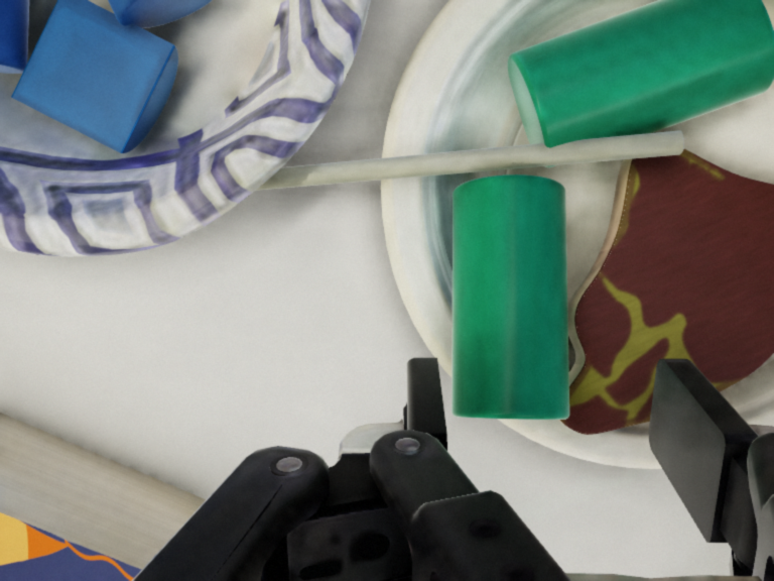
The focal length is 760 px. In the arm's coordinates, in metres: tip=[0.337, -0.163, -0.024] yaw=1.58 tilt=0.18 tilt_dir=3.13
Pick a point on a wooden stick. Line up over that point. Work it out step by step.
Wooden stick: at (412, 167)
Going straight down, the gripper lands at: (533, 379)
Offset right in the image ≈ -0.030 m
Offset up in the image ≈ 0.049 m
Image right, in the arm's axes = (cos(yaw), sin(yaw)) = (cos(1.58), sin(1.58)) = (-0.009, 1.000)
Image up, in the arm's axes = (-sin(yaw), cos(yaw)) = (-1.000, -0.009)
Move = offset right × image right + offset up × image up = -0.030 × (-0.009, 1.000) + 0.049 × (-1.000, -0.009) = (-0.049, -0.030) m
Target = tip + move = (0.337, -0.163) + (-0.049, -0.030) = (0.288, -0.193) m
Length of the move = √((-0.049)² + (-0.030)²) = 0.057 m
Already lined up (within 0.02 m)? 0.057 ≥ 0.02, so no
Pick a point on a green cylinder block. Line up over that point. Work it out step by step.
Green cylinder block: at (491, 283)
Going straight down, the gripper lands at: (533, 379)
Offset right in the image ≈ -0.010 m
Offset up in the image ≈ 0.021 m
Image right, in the arm's axes = (cos(yaw), sin(yaw)) = (cos(1.58), sin(1.58)) = (-0.009, 1.000)
Image up, in the arm's axes = (-sin(yaw), cos(yaw)) = (-1.000, -0.009)
Move = offset right × image right + offset up × image up = -0.010 × (-0.009, 1.000) + 0.021 × (-1.000, -0.009) = (-0.021, -0.010) m
Target = tip + move = (0.337, -0.163) + (-0.021, -0.010) = (0.316, -0.173) m
Length of the move = √((-0.021)² + (-0.010)²) = 0.023 m
Already lined up (within 0.02 m)? 0.023 ≥ 0.02, so no
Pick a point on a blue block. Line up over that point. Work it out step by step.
Blue block: at (82, 50)
Going straight down, the gripper lands at: (533, 379)
Offset right in the image ≈ -0.115 m
Offset up in the image ≈ 0.079 m
Image right, in the arm's axes = (cos(yaw), sin(yaw)) = (cos(1.58), sin(1.58)) = (-0.009, 1.000)
Image up, in the arm's axes = (-sin(yaw), cos(yaw)) = (-1.000, -0.009)
Move = offset right × image right + offset up × image up = -0.115 × (-0.009, 1.000) + 0.079 × (-1.000, -0.009) = (-0.078, -0.116) m
Target = tip + move = (0.337, -0.163) + (-0.078, -0.116) = (0.259, -0.279) m
Length of the move = √((-0.078)² + (-0.116)²) = 0.140 m
Already lined up (within 0.02 m)? 0.140 ≥ 0.02, so no
